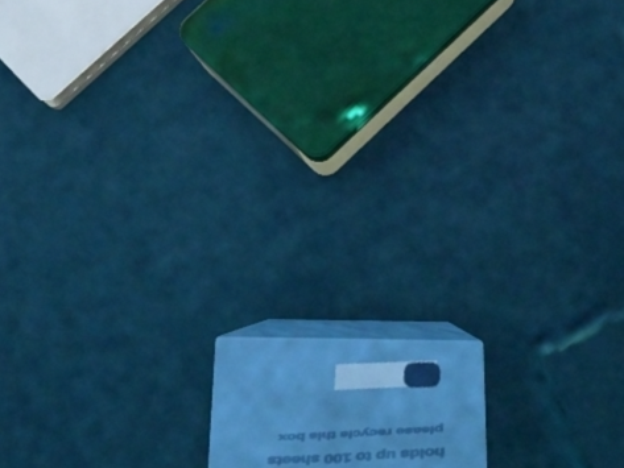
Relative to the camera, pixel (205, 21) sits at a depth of 163 millimeters.
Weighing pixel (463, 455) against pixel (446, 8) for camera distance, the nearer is pixel (463, 455).
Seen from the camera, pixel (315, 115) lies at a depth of 153 millimeters.
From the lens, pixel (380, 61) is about 152 millimeters away.
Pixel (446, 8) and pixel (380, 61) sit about 30 millimeters from each other.
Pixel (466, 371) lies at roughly 111 millimeters from the camera.
